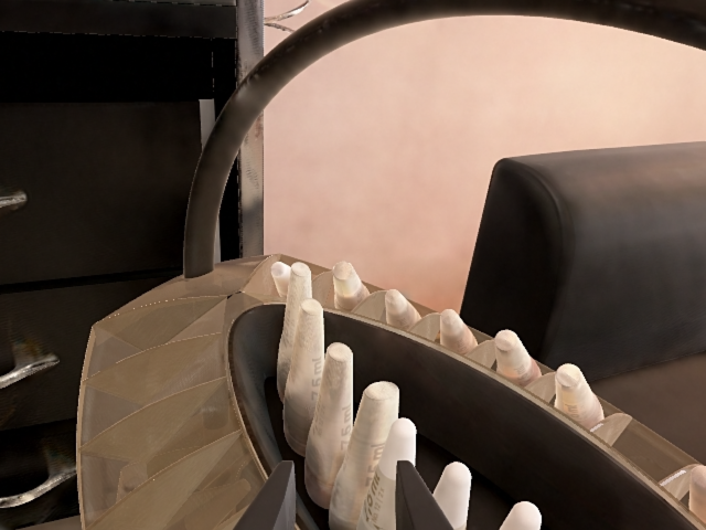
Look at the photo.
Q: What depth does the camera see the point at 639,393 at? Round it. Write numbers in words.
A: seventy-eight centimetres
Q: What depth does the camera see the point at 677,209 at? Round it. Write numbers in words.
A: sixty-eight centimetres
Q: What depth does the camera see the point at 67,241 at? Round it. Write numbers in words.
A: forty-two centimetres
